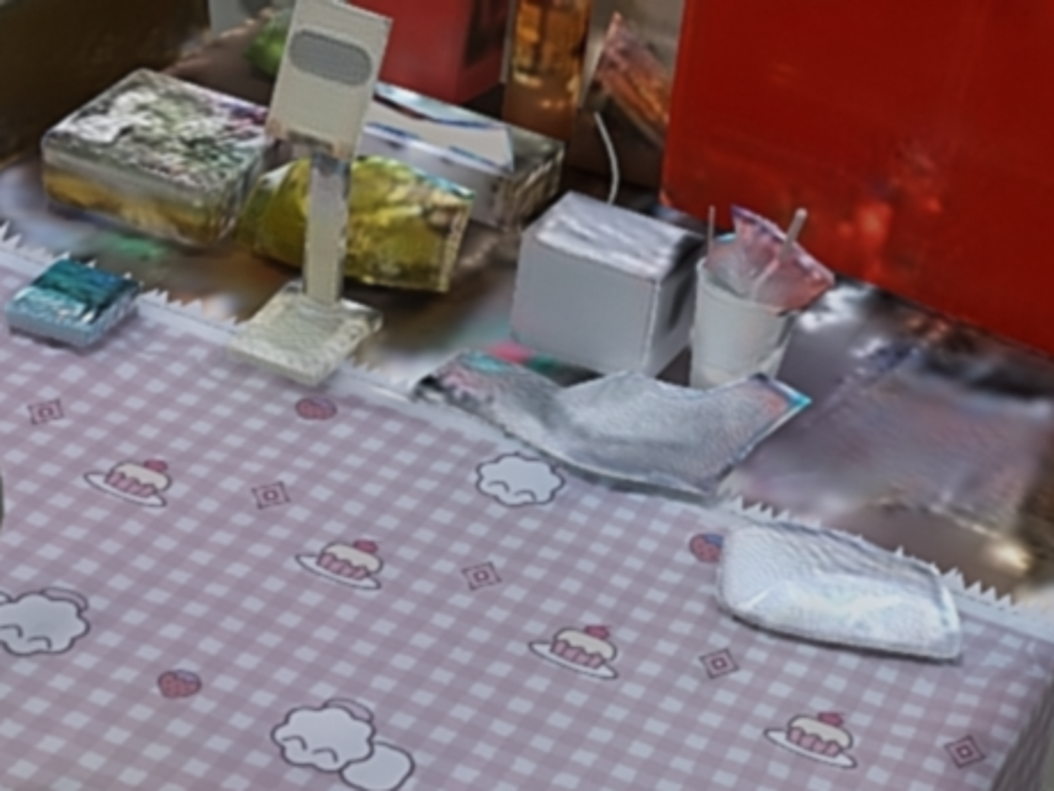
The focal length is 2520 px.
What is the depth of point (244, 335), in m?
1.703
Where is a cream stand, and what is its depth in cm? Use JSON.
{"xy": [299, 331], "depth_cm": 171.7}
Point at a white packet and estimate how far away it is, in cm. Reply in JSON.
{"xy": [858, 588], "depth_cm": 155.2}
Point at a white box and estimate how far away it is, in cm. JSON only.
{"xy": [599, 257], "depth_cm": 171.6}
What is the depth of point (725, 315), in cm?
170.6
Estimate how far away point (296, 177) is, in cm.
181.1
